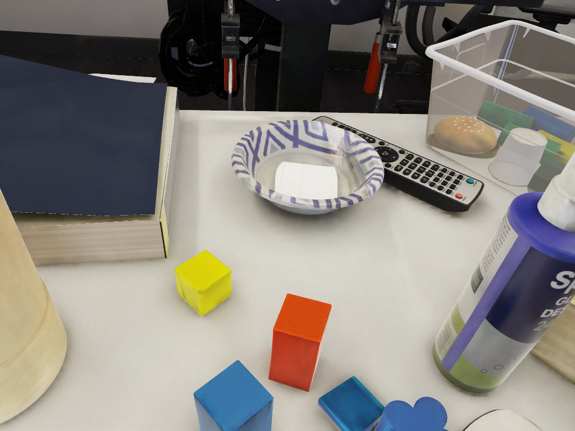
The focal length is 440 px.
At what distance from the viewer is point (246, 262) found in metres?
0.375

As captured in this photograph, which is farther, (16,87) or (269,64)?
(269,64)

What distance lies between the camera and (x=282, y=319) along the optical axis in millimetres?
263

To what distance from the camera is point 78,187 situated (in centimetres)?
34.9

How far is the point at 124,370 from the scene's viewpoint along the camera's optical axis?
0.294 metres

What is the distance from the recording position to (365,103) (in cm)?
226.4

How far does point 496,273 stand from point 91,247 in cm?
29.2

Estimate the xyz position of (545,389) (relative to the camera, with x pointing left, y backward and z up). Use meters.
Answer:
(-0.179, -0.306, -0.121)

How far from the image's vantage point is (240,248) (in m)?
0.386

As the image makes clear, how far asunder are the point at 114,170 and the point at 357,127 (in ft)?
1.020

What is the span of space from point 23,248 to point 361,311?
0.235 metres

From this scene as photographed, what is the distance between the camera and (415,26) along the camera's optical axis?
5.656 ft

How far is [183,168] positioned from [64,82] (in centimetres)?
15.8

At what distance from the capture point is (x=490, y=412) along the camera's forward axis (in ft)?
0.942

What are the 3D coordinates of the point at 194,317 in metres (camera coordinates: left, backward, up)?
(0.069, -0.329, -0.077)

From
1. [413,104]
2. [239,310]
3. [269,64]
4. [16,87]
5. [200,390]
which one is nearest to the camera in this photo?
[200,390]

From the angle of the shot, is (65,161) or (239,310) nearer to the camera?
(239,310)
